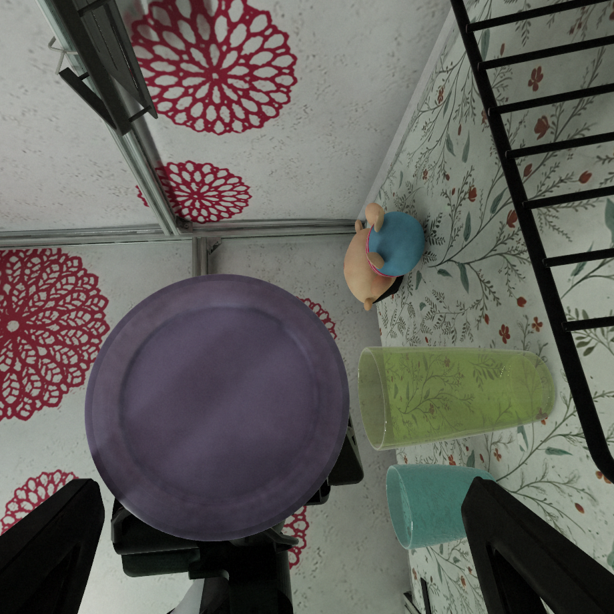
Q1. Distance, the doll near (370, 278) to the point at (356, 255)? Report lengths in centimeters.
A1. 4 cm

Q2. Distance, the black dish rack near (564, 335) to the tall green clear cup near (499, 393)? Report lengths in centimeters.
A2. 18 cm

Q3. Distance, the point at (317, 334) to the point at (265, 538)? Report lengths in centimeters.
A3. 26 cm

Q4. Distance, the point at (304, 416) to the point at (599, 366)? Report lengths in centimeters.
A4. 27 cm

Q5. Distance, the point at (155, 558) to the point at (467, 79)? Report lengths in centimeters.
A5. 53 cm

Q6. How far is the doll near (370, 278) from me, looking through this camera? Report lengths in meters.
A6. 0.58 m

